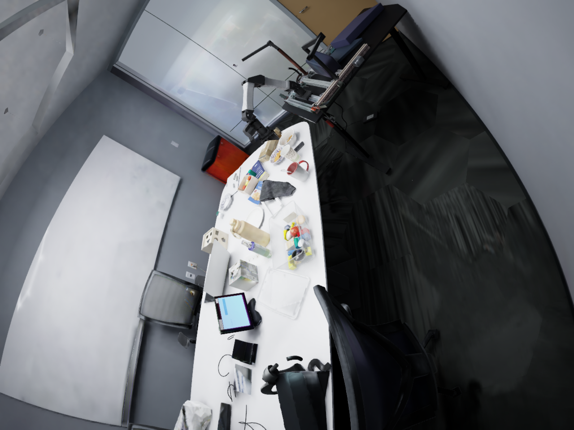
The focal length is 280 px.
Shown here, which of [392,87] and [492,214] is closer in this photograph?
[492,214]

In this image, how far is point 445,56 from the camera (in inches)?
54.57

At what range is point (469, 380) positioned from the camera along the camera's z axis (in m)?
1.084

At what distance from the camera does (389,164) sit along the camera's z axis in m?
2.188

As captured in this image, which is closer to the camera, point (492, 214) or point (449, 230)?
point (492, 214)

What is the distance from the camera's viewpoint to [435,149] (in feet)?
6.212

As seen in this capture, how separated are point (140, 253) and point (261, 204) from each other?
1.645m

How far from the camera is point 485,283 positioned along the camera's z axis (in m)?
1.260

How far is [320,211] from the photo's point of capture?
142.1 cm

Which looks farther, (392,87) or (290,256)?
(392,87)

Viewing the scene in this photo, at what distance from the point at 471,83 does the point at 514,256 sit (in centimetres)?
100.5

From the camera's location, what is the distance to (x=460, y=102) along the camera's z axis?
1.848 meters

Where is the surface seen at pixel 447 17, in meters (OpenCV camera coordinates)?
(0.671, -0.827, 0.816)

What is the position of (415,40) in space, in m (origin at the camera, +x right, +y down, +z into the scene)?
(1.263, -1.713, 2.158)

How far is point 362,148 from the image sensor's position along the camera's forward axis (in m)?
2.231

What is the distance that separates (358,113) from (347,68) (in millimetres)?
1254

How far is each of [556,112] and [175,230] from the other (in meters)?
3.414
